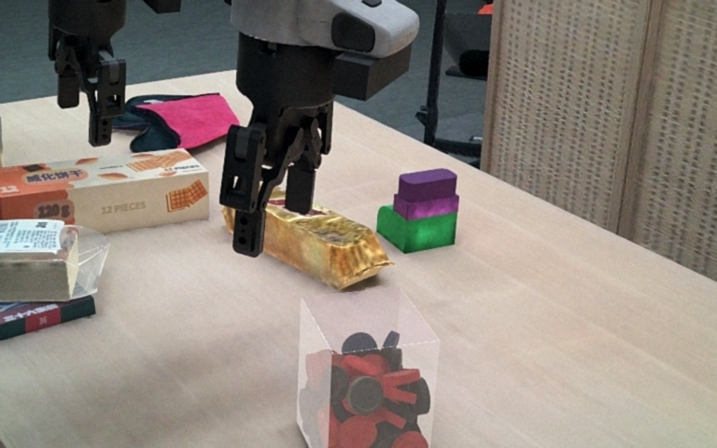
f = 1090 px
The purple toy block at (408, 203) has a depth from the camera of 111.4 centimetres.
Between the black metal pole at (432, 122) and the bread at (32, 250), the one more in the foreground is the bread.
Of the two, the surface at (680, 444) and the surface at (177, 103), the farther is the surface at (177, 103).
